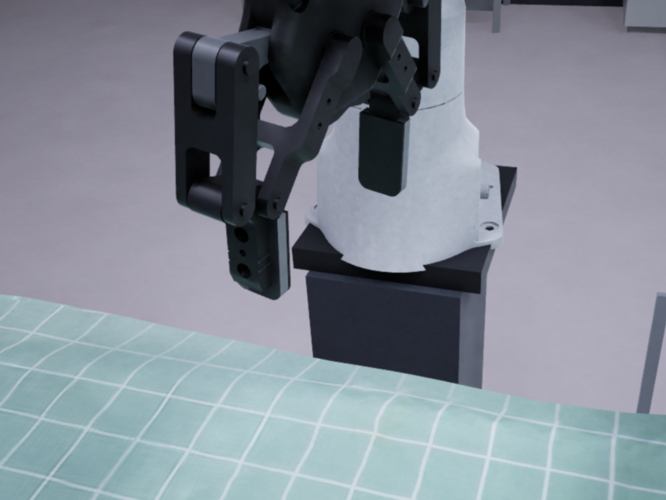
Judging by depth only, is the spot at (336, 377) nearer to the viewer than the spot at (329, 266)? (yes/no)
yes

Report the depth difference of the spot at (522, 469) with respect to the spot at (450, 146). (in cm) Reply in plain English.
My estimate is -15.3 cm.

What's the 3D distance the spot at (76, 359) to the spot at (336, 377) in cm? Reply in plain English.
Looks like 20.8 cm.

